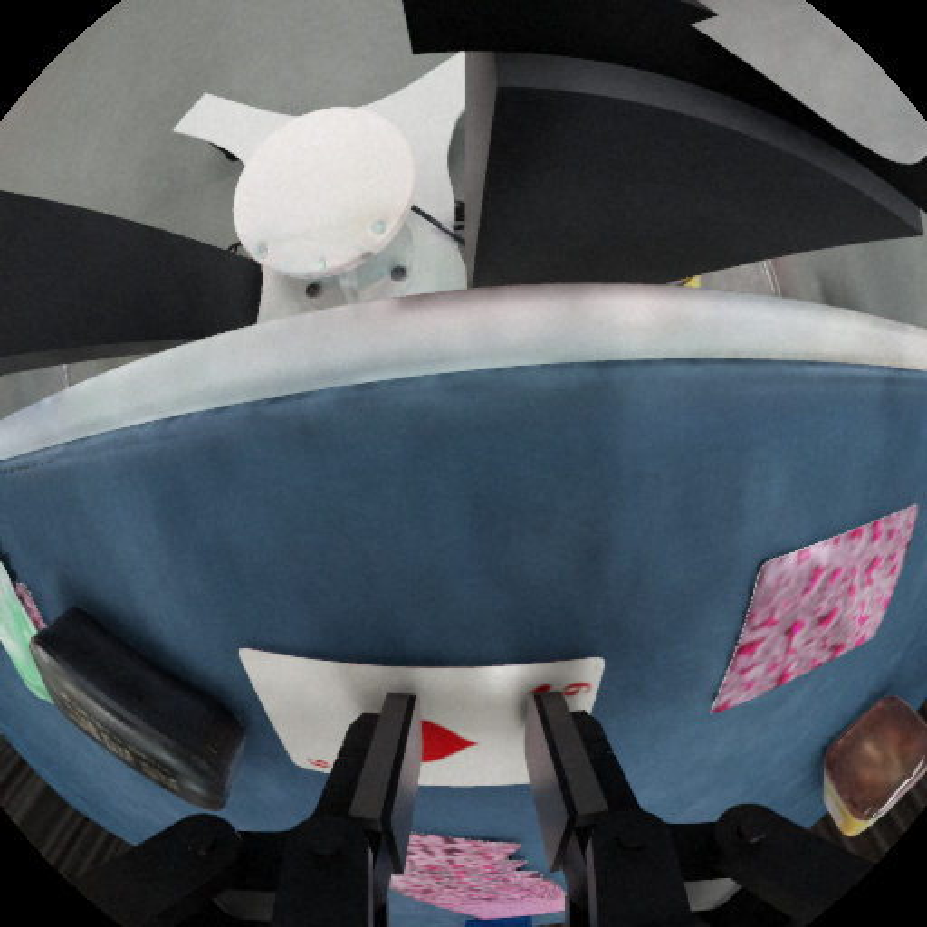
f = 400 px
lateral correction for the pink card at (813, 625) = right
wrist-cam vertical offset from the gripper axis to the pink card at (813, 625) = 0.012 metres up
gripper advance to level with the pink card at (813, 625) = 0.007 metres
